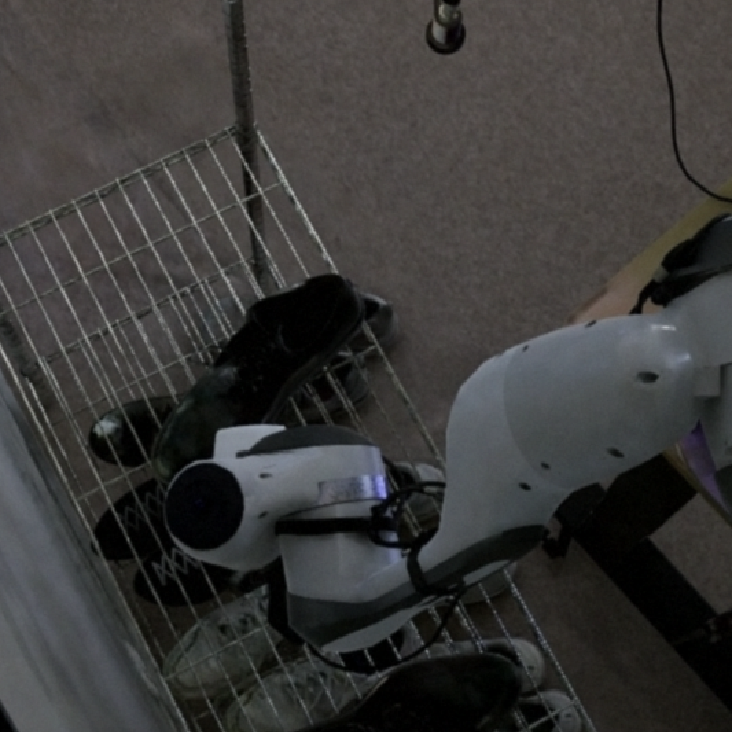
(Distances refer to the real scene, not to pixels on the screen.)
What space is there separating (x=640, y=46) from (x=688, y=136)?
0.614 feet

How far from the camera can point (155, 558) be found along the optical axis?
2082 millimetres

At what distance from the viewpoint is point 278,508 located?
118.6cm

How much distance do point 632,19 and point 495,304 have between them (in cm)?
58.8

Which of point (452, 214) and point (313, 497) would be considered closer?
point (313, 497)

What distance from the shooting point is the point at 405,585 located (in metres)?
1.13

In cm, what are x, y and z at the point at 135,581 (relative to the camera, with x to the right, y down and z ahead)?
(-32.2, 30.1, 209.5)

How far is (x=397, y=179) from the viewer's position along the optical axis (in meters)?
2.51

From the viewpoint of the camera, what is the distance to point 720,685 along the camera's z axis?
7.222 feet

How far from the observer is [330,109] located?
254.4 centimetres

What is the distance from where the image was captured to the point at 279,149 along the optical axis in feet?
8.26

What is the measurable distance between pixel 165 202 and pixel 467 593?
0.82m

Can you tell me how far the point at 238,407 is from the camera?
1693mm

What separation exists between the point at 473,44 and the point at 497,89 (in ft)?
0.31

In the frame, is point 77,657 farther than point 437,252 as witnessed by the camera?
No

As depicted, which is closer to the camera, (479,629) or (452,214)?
(479,629)

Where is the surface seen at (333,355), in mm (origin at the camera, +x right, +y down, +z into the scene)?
(-39, -13, 1773)
